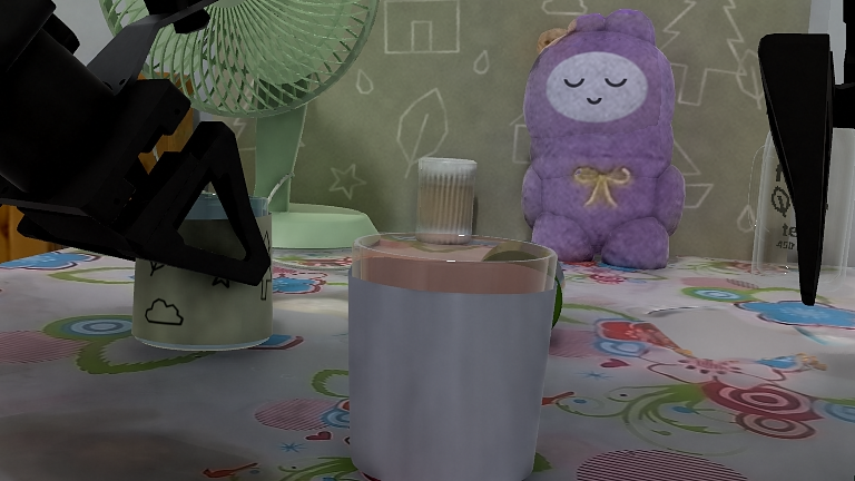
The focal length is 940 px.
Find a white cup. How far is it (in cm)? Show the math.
Position in the image: (442, 382)
Edges: (348, 356), (547, 356)
Span in the image = 547 − 348 = 199 px
Actual span ≈ 6.5 cm
Distance = focal length × actual span / span in the image = 940 × 6.5 / 199 = 30.7 cm
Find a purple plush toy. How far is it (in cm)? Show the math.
Position in the image: (599, 154)
Edges: (601, 262), (607, 16)
Span in the image = √((607 − 601)² + (262 − 16)²) = 246 px
Actual span ≈ 21.2 cm
Distance = focal length × actual span / span in the image = 940 × 21.2 / 246 = 81.0 cm
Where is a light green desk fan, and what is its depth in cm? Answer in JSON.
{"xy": [305, 42], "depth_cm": 72.8}
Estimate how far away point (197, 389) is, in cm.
39.0
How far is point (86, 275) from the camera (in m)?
0.625
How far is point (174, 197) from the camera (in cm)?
37.9
